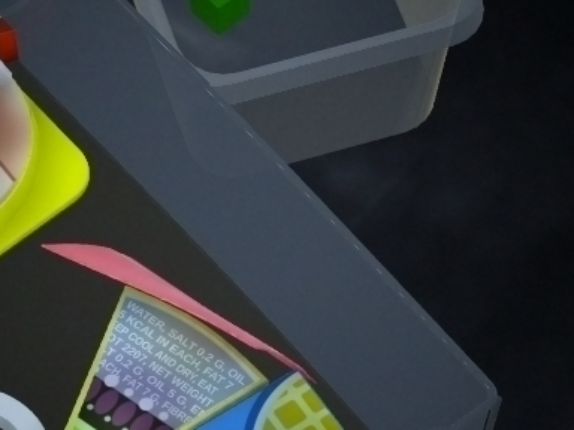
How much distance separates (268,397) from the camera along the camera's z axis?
0.874 metres

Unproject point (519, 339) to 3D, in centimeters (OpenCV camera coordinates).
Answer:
(15.9, 8.6, 188.6)

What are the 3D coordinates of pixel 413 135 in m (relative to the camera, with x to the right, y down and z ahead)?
(0.090, -0.057, 1.970)

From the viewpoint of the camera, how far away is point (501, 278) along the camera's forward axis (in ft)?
6.269

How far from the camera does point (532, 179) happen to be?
1952 millimetres

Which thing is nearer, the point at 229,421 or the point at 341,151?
the point at 229,421

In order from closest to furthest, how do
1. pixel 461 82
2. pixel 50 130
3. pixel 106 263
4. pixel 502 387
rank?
pixel 106 263
pixel 50 130
pixel 502 387
pixel 461 82

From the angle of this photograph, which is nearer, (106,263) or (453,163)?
(106,263)

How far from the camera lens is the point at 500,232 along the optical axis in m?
1.930

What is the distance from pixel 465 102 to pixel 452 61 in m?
0.036

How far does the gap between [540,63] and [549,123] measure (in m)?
0.052

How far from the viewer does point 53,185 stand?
36.60 inches

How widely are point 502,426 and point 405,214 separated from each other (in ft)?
0.580

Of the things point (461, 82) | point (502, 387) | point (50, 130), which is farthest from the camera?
point (461, 82)

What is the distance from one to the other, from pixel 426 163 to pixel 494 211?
6.1 centimetres

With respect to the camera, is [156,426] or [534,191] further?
[534,191]

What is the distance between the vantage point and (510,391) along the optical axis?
6.121 feet

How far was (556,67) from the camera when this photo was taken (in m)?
2.002

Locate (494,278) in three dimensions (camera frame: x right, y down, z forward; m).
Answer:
(0.144, 0.044, 1.911)

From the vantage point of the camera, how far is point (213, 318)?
2.749ft

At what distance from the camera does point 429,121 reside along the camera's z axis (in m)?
1.976

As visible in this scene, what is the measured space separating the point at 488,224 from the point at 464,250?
0.027 m

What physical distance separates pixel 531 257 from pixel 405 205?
96 millimetres
